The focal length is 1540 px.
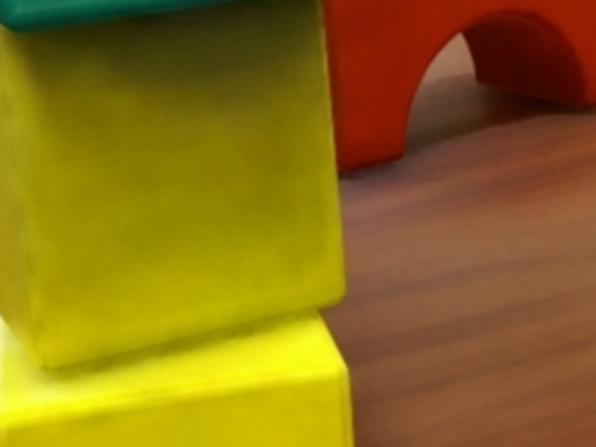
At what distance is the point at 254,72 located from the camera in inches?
5.03

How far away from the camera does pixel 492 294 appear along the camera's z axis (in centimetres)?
17.8

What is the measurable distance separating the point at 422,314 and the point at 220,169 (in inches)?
2.06

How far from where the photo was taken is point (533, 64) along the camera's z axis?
25.7 cm

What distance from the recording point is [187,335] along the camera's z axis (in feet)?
0.431

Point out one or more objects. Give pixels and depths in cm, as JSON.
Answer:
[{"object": "yellow block", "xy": [54, 443], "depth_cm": 12.3}]

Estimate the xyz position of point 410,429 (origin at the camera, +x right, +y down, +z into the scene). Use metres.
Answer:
(0.011, 0.020, 0.147)

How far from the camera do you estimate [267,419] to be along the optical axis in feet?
0.411

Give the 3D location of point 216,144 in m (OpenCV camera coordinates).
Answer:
(-0.007, -0.007, 0.128)

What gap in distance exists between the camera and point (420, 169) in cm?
22.9

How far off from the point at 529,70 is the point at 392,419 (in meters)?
0.122

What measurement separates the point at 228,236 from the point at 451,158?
0.350ft

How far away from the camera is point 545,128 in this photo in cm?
24.5

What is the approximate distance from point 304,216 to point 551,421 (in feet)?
0.109

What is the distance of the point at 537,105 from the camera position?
0.259m
